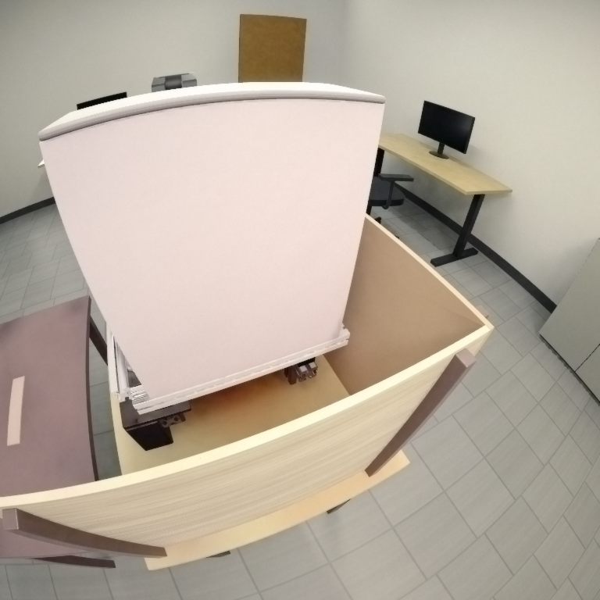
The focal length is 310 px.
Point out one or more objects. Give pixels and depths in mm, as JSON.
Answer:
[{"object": "washing machine", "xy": [153, 191], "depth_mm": 272}]

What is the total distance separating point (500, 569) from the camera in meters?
0.80

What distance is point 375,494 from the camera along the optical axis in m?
1.14

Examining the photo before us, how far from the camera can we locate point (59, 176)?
0.695 ft

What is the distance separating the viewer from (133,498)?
0.634ft

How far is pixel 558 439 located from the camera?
1.26m

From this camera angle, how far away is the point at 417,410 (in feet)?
1.21

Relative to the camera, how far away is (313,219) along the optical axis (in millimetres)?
390

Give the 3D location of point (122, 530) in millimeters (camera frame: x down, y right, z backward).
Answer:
(269, -208, -250)

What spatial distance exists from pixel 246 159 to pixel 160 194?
0.313ft

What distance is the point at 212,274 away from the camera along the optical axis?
375mm

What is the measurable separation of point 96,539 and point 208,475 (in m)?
0.21

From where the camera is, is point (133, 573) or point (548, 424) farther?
point (548, 424)

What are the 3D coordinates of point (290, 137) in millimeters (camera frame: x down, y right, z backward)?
(-174, -10, -300)

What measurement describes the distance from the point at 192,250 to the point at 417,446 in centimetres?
141.3

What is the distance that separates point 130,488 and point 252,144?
32.9 centimetres

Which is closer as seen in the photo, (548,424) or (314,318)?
(314,318)

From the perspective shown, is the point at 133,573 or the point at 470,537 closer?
the point at 133,573
